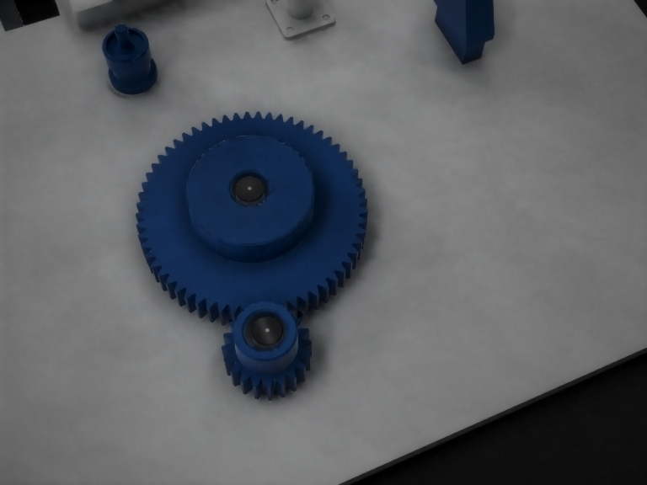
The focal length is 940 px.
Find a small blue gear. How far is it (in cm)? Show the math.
Position in the image: (275, 365)
Opposite edges: (222, 351), (311, 351)
Size in the image = 311 - 222 = 89 px
Actual size ~ 2.3 cm
Depth = focal length * actual size / size in the image = 940 * 2.3 / 89 = 24.3 cm
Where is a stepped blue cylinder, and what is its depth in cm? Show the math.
Position in the image: (136, 67)
Opposite edges: (107, 65), (150, 52)
Size in the image = sqrt((150 - 107)**2 + (65 - 52)**2) = 45 px
Actual size ~ 1.3 cm
Depth = focal length * actual size / size in the image = 940 * 1.3 / 45 = 27.2 cm
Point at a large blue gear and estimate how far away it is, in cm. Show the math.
Position in the image: (221, 235)
Opposite edges: (136, 227), (366, 206)
Size in the image = sqrt((366 - 136)**2 + (227 - 206)**2) = 231 px
Actual size ~ 6.2 cm
Depth = focal length * actual size / size in the image = 940 * 6.2 / 231 = 25.2 cm
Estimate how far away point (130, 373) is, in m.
0.244
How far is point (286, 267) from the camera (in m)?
0.247
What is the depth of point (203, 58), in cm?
28.9
